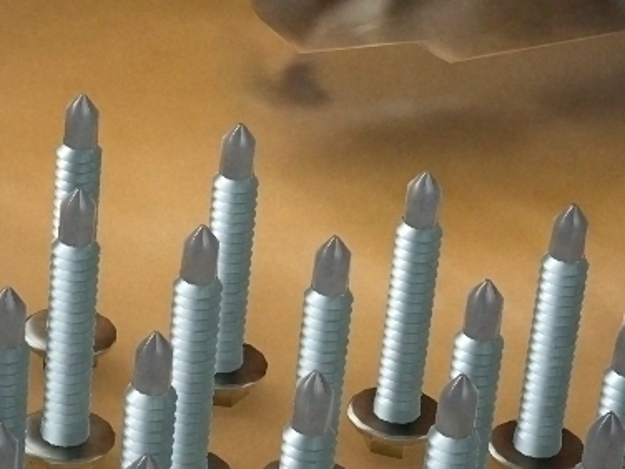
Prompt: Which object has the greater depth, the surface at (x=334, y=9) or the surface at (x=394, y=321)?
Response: The surface at (x=334, y=9).

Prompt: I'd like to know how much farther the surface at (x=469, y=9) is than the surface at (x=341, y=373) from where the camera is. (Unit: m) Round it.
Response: Roughly 0.09 meters.

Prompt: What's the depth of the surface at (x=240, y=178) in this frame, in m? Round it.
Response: Roughly 0.39 meters.

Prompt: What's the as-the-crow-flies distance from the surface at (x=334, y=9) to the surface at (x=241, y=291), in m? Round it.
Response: Roughly 0.07 meters.

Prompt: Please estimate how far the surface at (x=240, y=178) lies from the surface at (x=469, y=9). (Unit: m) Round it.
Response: Roughly 0.09 meters.

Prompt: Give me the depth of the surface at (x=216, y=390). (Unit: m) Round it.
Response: Roughly 0.40 meters.

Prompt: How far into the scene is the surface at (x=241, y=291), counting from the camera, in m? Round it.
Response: Roughly 0.40 meters.

